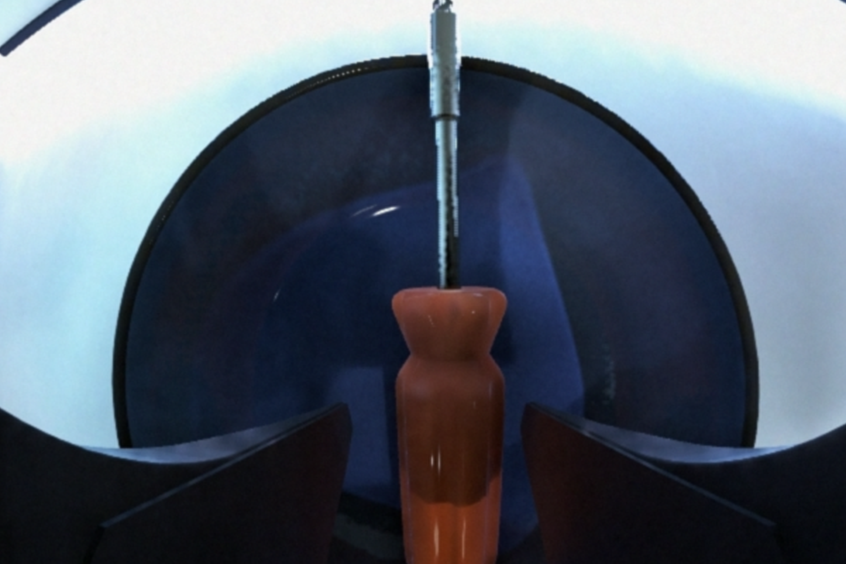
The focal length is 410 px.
**Question:** What is the separation between the fingertips and the point at (403,175)? Tell me briefly.
**Answer:** Approximately 0.081 meters.

**Question:** What is the separation between the fingertips and the point at (516,301)? Tell me briefly.
**Answer:** Approximately 0.056 meters.

**Question:** What is the separation between the fingertips and the point at (481,176)? Tell me briefly.
**Answer:** Approximately 0.081 meters.

